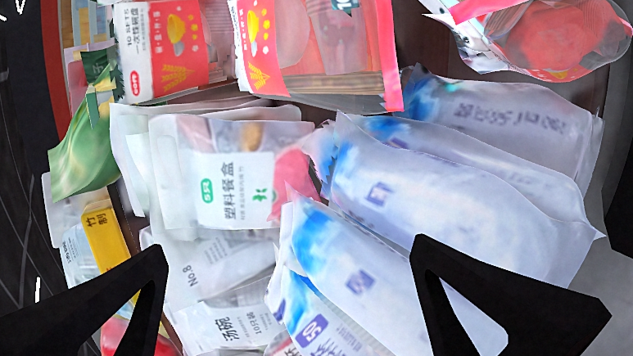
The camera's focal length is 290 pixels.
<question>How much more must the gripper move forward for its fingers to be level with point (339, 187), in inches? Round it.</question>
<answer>Looks like 6 inches.</answer>
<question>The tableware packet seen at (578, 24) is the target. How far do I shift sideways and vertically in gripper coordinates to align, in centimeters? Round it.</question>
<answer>In the tool frame, pointing the fingers straight at the tableware packet seen at (578, 24) calls for a shift of 29 centimeters to the right and 13 centimeters up.</answer>
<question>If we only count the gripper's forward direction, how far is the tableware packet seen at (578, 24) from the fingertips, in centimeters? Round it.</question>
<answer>The tableware packet seen at (578, 24) is 11 centimeters ahead.</answer>
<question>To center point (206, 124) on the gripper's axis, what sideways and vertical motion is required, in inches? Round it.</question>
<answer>To center point (206, 124) on the tool axis, the gripper moves 3 inches to the left and 1 inch down.</answer>
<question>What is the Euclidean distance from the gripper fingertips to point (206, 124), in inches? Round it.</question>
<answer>Around 10 inches to point (206, 124).</answer>
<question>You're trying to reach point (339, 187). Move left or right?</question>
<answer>right</answer>
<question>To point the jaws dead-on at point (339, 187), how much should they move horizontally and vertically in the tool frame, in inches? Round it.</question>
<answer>Aligning the claw with point (339, 187) in the tool frame takes 2 inches to the right and 2 inches down.</answer>
